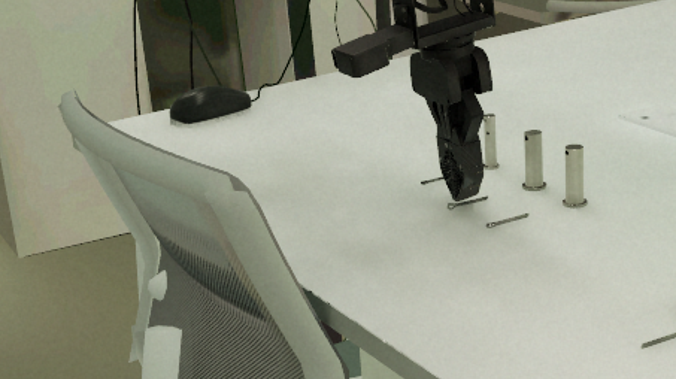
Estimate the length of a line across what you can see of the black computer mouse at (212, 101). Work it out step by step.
True size ≈ 11.5 cm
Endpoints: (168, 112), (247, 93)
Apparent size = √((247 − 168)² + (112 − 93)²) = 81 px
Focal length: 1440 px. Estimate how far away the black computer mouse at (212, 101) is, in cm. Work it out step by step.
Depth = focal length × true size / apparent size = 1440 × 11.5 / 81 = 204.4 cm
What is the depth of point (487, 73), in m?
1.49
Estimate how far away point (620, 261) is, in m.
1.40
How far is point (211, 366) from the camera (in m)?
1.61
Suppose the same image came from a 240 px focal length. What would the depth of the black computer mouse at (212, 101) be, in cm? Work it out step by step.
Depth = focal length × true size / apparent size = 240 × 11.5 / 81 = 34.1 cm
